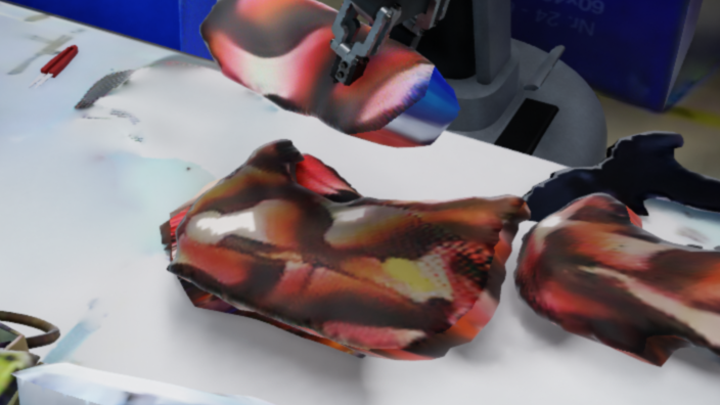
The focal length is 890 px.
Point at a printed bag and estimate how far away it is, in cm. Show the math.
Location: (255, 31)
Endpoints: (210, 12), (448, 125)
Span in pixels = √((448 − 210)² + (125 − 12)²) = 263 px
Real span ≈ 22.8 cm
Depth = focal length × real span / span in pixels = 890 × 22.8 / 263 = 77.2 cm
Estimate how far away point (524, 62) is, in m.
1.624
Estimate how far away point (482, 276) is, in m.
0.716
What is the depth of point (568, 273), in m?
0.721
